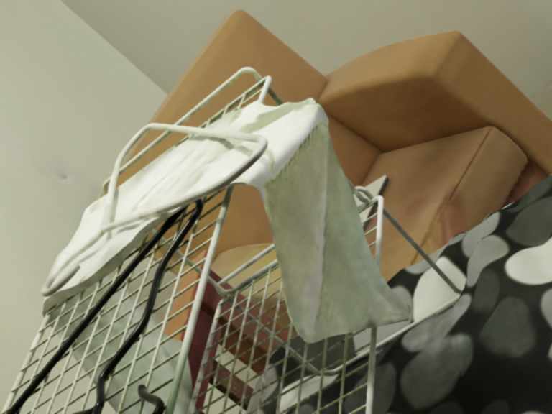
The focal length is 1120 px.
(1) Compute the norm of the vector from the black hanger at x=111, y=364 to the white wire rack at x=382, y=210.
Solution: Around 43.2 cm, point to point.
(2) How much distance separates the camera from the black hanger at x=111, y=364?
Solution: I'd estimate 84.4 cm.
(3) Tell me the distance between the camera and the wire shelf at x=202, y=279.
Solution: It's about 84.8 cm away.
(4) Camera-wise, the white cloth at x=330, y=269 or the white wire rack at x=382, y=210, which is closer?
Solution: Pretty sure it's the white cloth.
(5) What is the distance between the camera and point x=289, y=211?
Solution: Estimated at 94.7 cm.
